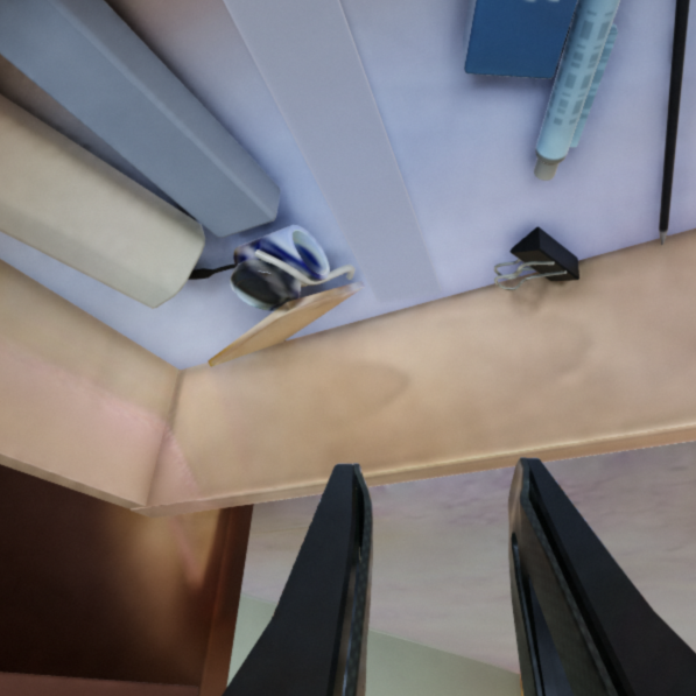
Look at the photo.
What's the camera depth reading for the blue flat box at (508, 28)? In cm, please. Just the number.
13.9
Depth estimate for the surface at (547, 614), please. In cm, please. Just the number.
7.6
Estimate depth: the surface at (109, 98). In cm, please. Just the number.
16.1
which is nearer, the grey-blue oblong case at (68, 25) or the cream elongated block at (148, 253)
grey-blue oblong case
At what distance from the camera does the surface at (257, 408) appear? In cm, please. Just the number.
28.4
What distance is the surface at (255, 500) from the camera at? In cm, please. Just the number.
27.2
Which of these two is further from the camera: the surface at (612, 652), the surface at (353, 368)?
surface at (353, 368)
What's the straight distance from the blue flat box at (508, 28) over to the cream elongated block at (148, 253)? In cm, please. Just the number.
12.6
